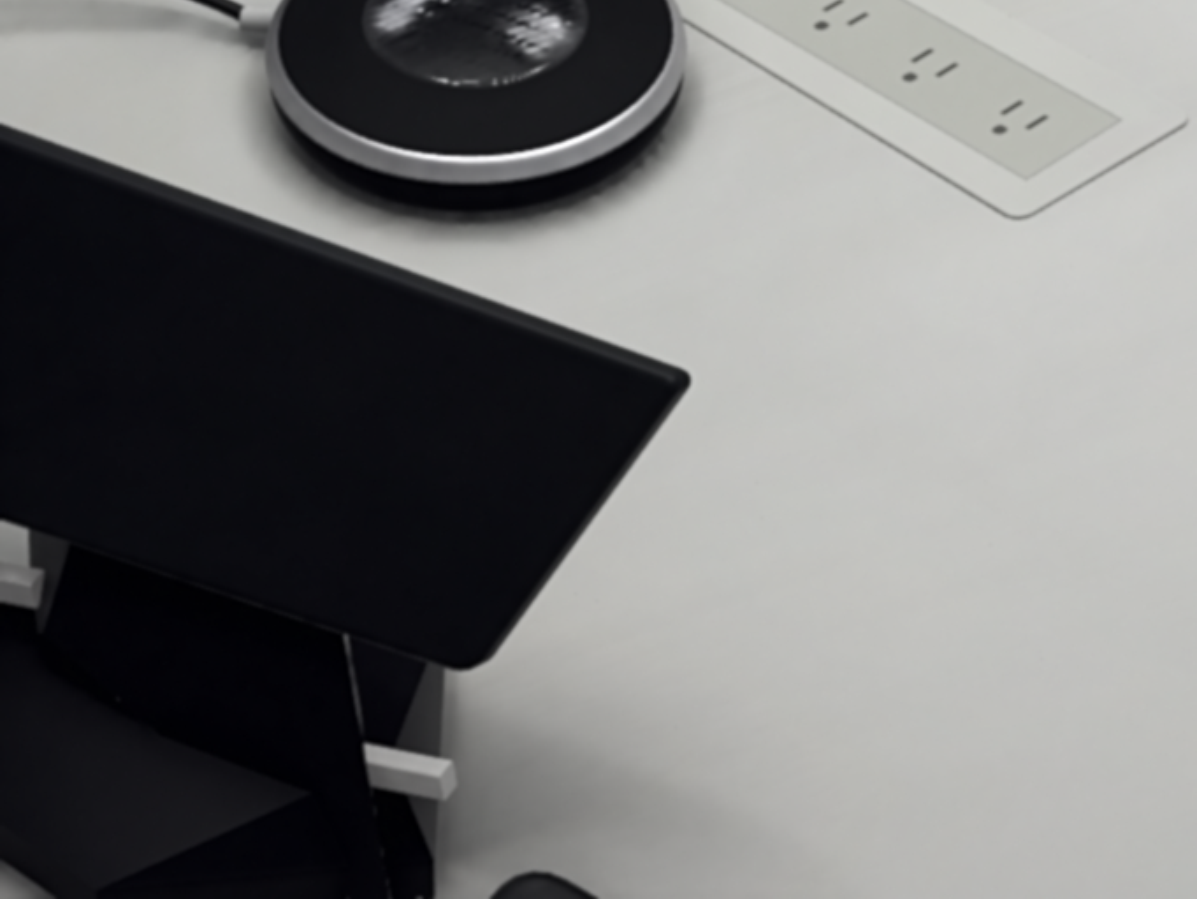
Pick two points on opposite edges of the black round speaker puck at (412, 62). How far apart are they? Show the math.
Actual size: about 13.4 cm
Opposite edges: (265, 62), (685, 62)
Apparent size = 685 - 265 = 420 px
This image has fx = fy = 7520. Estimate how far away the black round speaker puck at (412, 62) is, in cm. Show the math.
Distance from the camera = focal length * actual size / apparent size = 7520 * 13.4 / 420 = 239.9 cm
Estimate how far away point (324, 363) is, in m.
2.10
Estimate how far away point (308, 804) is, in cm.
213.5
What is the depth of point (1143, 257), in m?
2.38
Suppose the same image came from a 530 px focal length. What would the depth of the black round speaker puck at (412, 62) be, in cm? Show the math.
Distance from the camera = focal length * actual size / apparent size = 530 * 13.4 / 420 = 16.9 cm
